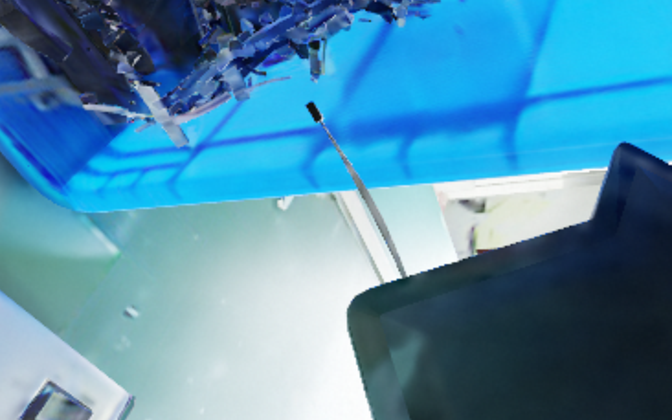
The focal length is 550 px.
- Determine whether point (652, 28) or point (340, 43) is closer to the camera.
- point (652, 28)
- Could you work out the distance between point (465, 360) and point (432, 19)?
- 32 cm
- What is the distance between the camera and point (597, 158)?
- 23 cm
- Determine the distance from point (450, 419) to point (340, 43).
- 34 cm
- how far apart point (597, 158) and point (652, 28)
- 11 cm
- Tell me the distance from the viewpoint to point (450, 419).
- 12 cm
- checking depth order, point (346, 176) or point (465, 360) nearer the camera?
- point (465, 360)
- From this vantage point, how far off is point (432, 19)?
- 39 cm
